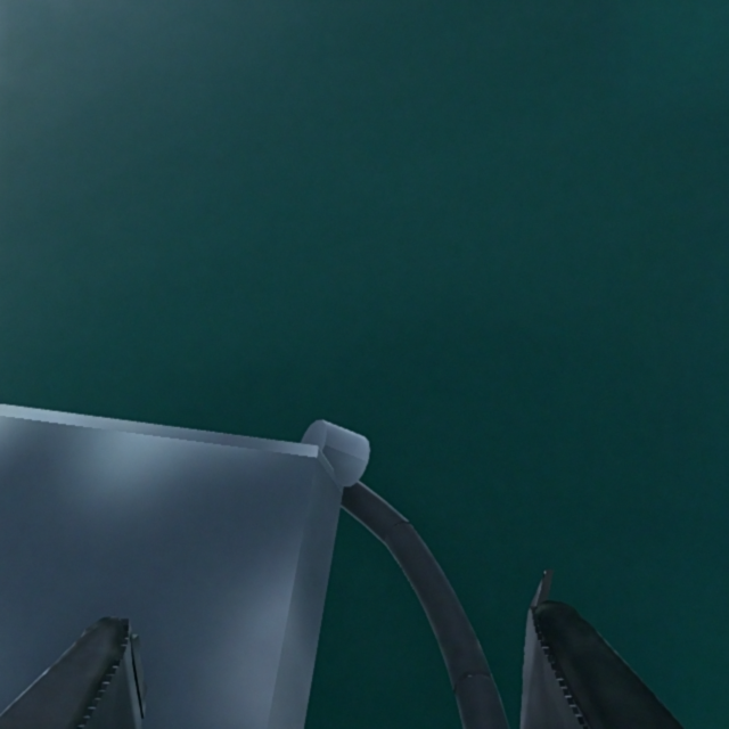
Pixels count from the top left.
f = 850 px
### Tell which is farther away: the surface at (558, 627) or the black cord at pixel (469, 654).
the black cord at pixel (469, 654)

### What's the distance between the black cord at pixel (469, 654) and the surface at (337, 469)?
about 3.4 cm

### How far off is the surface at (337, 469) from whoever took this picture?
about 12.9 cm

